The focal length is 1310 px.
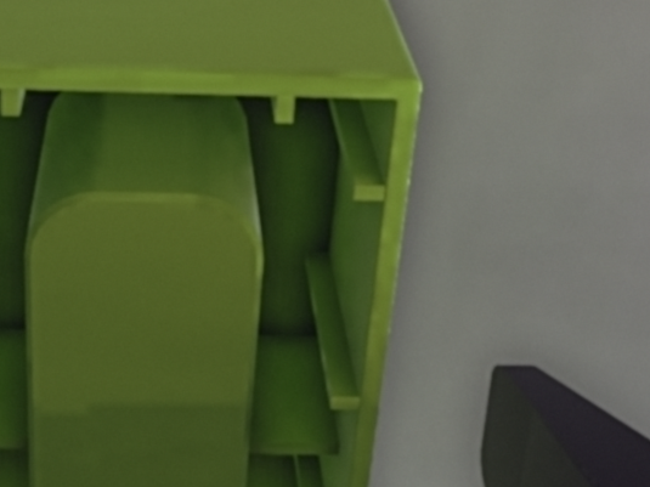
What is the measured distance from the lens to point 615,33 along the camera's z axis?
4.06 inches

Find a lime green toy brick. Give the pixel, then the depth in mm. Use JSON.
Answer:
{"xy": [216, 412], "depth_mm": 88}

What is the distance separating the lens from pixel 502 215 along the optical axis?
0.111 m

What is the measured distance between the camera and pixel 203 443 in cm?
8.9

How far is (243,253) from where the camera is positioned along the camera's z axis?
0.081 meters

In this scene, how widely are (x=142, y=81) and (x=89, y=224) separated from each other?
0.034 ft

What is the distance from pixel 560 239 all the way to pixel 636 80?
0.050 ft

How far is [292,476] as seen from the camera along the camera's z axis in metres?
0.115

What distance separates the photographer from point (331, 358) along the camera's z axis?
92 mm

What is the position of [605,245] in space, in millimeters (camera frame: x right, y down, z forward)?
(23, 0, 114)

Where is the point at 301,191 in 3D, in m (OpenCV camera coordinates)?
(-0.002, -0.004, 0.100)

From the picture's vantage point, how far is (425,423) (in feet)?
0.400

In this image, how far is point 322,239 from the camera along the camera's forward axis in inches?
4.03
